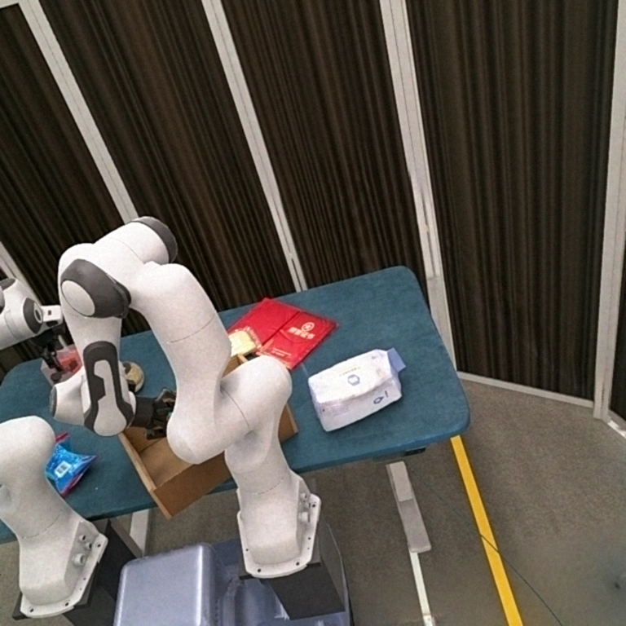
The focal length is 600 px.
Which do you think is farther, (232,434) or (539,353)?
(539,353)

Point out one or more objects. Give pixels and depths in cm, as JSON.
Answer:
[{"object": "red certificate folder", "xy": [283, 342], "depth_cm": 177.0}, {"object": "blue snack bag", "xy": [68, 465], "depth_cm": 152.1}]

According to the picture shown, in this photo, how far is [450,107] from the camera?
1728 mm

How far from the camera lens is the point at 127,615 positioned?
1.181 metres

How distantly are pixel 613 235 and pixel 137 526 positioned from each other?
1.931 meters

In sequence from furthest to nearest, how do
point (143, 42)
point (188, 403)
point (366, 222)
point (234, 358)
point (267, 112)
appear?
point (366, 222) → point (267, 112) → point (143, 42) → point (234, 358) → point (188, 403)

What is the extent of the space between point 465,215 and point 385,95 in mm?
460

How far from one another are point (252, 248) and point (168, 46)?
0.745 metres

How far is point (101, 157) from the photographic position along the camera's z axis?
1.936 m

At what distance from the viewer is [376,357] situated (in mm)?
1476

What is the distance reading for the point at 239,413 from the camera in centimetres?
106.6

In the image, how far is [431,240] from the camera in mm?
2064

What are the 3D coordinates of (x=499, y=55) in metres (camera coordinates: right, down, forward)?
(0.490, -0.676, 1.568)

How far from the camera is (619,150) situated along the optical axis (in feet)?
5.101

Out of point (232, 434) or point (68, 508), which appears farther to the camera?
point (68, 508)

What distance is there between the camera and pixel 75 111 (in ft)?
6.045

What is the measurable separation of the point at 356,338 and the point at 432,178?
1.967ft

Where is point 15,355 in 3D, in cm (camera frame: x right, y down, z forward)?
(-112.5, 16.2, 225.8)
